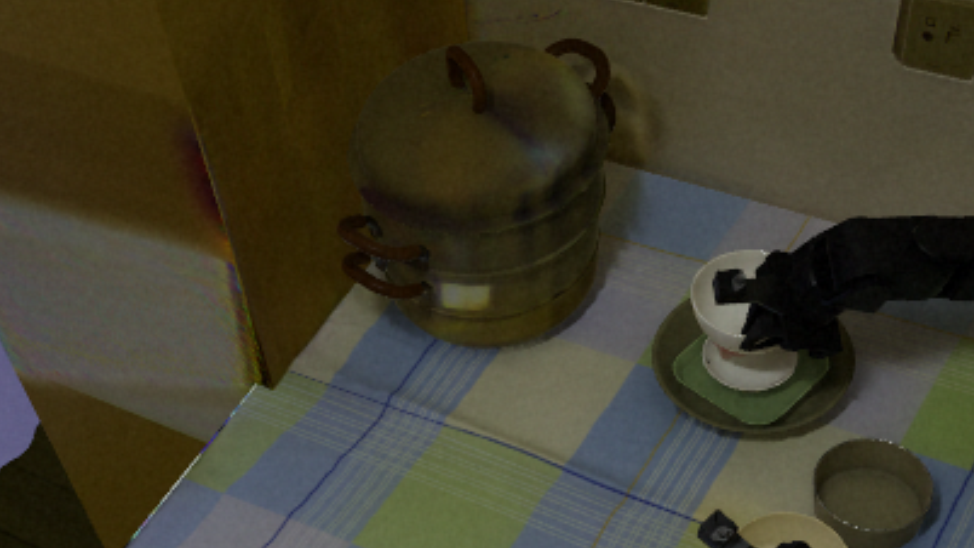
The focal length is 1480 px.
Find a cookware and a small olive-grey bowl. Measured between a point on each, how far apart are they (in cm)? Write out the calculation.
Cookware: pixel (415, 166), depth: about 149.4 cm
Small olive-grey bowl: pixel (892, 488), depth: about 148.6 cm
Gap across the image: about 58.0 cm
Depth gap = 149.4 - 148.6 = 0.8 cm
Straight-line distance = sqrt(gap across the image^2 + depth gap^2) = sqrt(58.0^2 + 0.8^2) = 58.0 cm
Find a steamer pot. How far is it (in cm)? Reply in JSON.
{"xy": [510, 299], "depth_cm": 158.6}
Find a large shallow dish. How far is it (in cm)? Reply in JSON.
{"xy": [669, 333], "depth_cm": 162.6}
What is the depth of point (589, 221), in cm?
157.2
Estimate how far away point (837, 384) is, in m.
1.556
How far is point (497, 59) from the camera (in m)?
1.567
